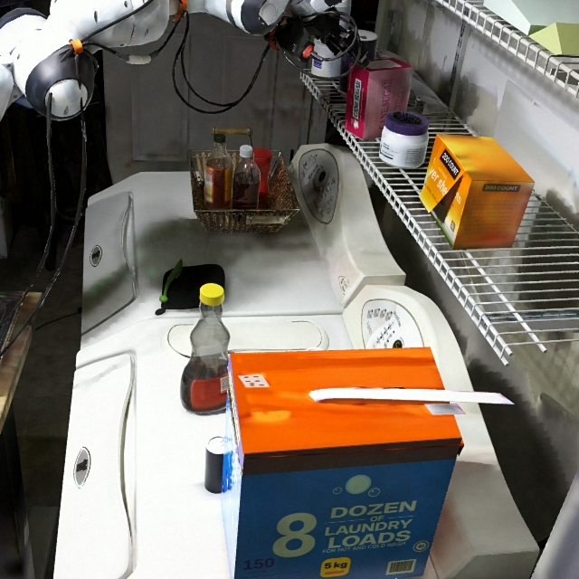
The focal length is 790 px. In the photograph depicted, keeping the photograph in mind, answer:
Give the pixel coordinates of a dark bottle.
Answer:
(247, 198)

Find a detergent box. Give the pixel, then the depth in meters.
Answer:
(330, 502), 1.020 meters

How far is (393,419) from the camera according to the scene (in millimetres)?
1016

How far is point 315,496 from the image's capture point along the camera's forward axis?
100.8 cm

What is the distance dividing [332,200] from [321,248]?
124 millimetres

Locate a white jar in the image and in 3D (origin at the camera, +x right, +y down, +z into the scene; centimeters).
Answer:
(410, 157), at (24.0, -26.2, 156.4)

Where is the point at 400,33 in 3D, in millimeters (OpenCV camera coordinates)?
(315, -729, 2235)

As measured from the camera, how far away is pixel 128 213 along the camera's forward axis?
2022 mm

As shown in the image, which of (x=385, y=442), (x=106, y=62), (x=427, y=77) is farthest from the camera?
(x=106, y=62)

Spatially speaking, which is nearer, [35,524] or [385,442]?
[385,442]

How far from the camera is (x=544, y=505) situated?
1626 millimetres

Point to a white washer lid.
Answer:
[90, 523]

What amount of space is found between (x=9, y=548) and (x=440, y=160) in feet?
4.082

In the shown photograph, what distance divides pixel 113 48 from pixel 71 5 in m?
2.018

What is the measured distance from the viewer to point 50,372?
2810 mm

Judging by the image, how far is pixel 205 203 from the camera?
6.576 feet

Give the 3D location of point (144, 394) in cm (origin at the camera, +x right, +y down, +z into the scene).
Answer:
(-26.3, 19.1, 142.3)

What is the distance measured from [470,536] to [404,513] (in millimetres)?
137

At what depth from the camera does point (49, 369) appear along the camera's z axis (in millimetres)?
2821

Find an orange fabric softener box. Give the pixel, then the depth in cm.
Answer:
[467,213], 128.4 cm

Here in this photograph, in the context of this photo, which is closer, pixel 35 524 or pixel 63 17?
pixel 63 17

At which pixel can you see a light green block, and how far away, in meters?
[561,42], 0.962 meters

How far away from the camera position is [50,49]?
3.934ft
